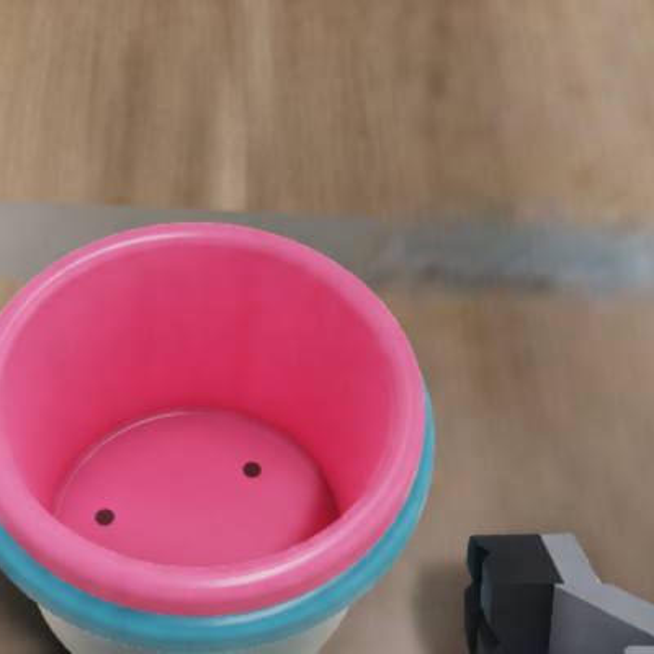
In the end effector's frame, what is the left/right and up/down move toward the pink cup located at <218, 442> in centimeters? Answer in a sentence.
Jog 0.2cm to the right and 0.9cm up.
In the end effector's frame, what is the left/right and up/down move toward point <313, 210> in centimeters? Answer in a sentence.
Jog 2.0cm to the right and 3.7cm up.
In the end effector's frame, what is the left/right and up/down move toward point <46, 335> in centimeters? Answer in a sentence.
Jog 2.3cm to the left and 3.5cm up.
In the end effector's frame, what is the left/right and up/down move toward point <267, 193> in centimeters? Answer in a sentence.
Jog 1.1cm to the right and 4.0cm up.
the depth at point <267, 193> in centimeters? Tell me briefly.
Somewhere near 25.5cm.
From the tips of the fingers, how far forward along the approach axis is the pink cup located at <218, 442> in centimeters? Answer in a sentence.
The pink cup located at <218, 442> is 2.8cm ahead.
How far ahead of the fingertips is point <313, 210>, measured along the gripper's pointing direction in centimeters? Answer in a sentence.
I'd say 8.2cm.
